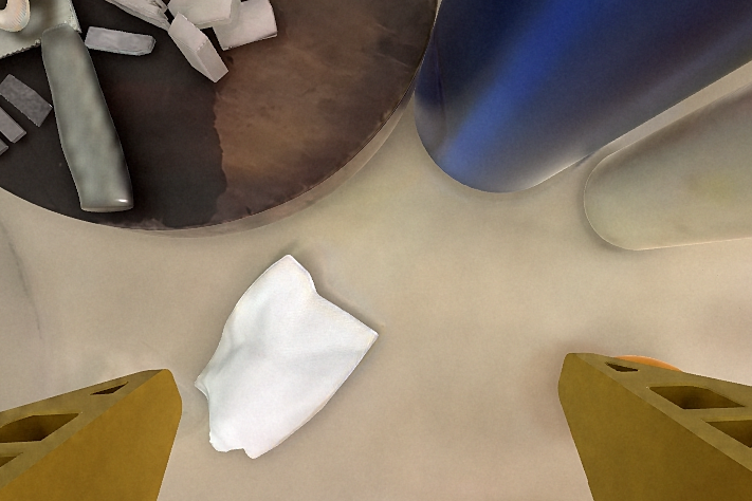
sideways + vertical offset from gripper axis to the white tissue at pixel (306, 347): left 4 centimeters, down 8 centimeters
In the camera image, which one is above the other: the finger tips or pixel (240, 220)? pixel (240, 220)
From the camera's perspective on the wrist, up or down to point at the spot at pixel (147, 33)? up
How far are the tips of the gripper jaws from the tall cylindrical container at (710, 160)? 18 centimeters
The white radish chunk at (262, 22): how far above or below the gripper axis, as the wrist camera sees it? up 9 centimeters
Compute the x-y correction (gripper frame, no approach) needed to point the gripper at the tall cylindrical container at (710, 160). right 15 centimeters, up 3 centimeters
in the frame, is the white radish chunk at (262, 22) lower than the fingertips no
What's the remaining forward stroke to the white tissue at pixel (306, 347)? 11 centimeters
